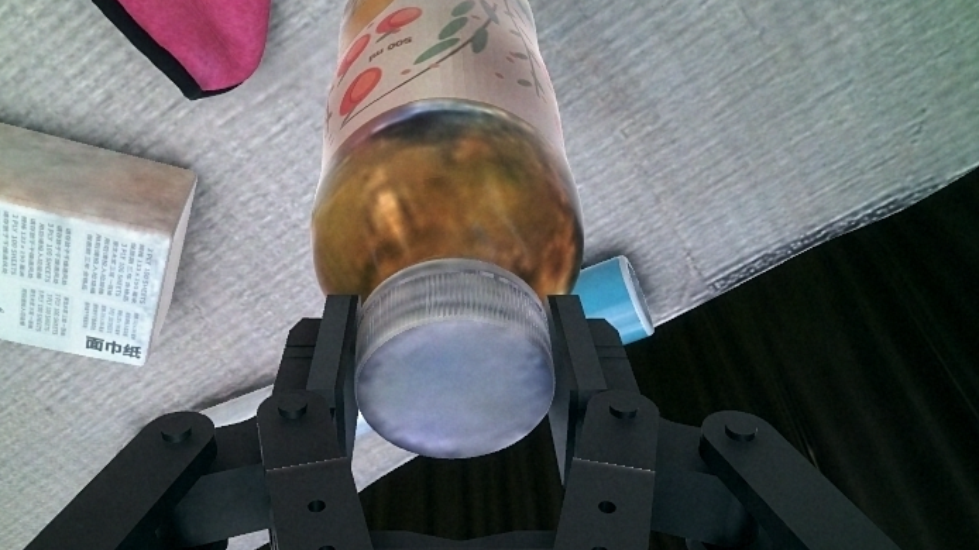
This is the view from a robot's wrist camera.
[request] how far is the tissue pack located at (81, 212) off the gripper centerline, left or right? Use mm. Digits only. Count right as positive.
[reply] -158
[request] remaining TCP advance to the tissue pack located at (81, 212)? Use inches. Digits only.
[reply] 8.2
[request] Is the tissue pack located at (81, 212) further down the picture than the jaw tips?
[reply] no
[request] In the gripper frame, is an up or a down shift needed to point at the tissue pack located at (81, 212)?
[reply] down
